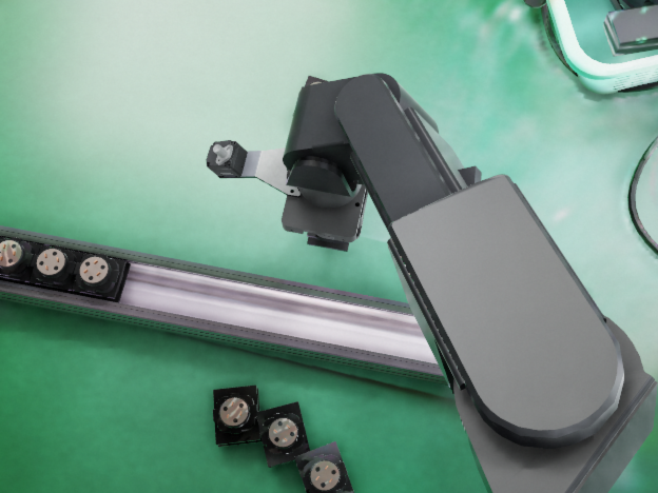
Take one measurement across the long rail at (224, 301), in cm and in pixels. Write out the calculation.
Actual span ~ 7.2 cm
Opposite edges: (217, 341), (230, 269)
Span in pixels = sqrt((230 - 217)**2 + (341 - 269)**2) = 73 px
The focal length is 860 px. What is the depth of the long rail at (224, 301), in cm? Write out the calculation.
Depth = focal length * actual span / span in pixels = 860 * 7.2 / 73 = 84.8 cm
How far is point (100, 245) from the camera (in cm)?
84.1
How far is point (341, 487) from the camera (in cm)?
78.8
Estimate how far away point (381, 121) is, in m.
0.59
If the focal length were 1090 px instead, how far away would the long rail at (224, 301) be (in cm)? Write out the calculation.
Depth = focal length * actual span / span in pixels = 1090 * 7.2 / 73 = 107.5 cm
